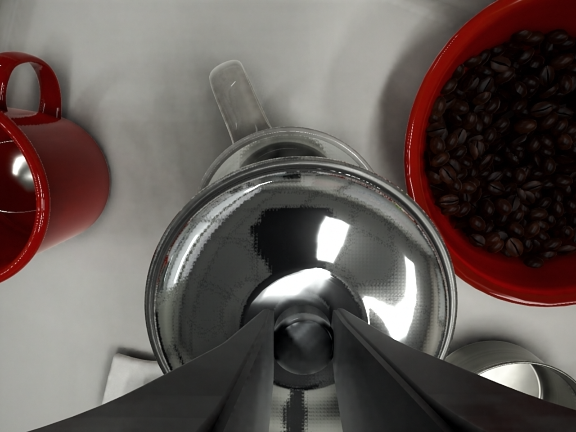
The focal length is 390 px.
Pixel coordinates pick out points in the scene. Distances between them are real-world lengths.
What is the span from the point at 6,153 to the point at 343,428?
0.235m

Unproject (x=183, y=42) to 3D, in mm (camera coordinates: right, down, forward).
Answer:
(-64, -105, 239)

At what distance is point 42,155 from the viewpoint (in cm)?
18.3

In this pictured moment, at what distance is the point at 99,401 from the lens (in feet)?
0.916

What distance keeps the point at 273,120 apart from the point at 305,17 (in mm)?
63

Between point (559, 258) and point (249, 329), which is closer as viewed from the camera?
point (249, 329)

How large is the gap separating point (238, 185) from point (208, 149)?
0.150 m

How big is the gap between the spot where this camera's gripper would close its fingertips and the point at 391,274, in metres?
0.028

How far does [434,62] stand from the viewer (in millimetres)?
189

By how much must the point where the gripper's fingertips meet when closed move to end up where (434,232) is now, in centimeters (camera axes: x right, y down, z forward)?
(3.9, -2.3, 0.8)

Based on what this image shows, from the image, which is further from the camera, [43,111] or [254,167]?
[43,111]

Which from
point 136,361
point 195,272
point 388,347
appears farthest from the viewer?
point 136,361

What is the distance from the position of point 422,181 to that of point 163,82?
0.165m

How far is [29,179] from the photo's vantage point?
0.234 m

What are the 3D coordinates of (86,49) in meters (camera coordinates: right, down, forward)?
(-0.122, -0.101, 0.238)

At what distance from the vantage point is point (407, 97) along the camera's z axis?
24.6 cm

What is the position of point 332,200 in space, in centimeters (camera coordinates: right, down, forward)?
(1.2, -0.4, 10.5)

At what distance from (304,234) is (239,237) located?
1.7 cm

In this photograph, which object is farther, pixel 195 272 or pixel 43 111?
pixel 43 111

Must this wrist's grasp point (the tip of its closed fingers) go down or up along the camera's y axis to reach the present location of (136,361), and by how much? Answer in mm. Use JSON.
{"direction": "down", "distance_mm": 69}

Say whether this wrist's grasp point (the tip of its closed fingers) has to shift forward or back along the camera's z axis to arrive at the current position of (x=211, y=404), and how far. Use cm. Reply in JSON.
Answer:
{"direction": "back", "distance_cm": 6.6}

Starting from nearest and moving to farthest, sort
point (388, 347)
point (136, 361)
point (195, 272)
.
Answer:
point (388, 347) → point (195, 272) → point (136, 361)

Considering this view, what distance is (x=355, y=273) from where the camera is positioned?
0.106 meters

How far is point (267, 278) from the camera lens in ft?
0.346

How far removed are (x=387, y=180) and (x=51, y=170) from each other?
0.159 meters

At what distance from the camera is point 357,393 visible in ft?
0.235

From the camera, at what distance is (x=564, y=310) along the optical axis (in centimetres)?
27.0
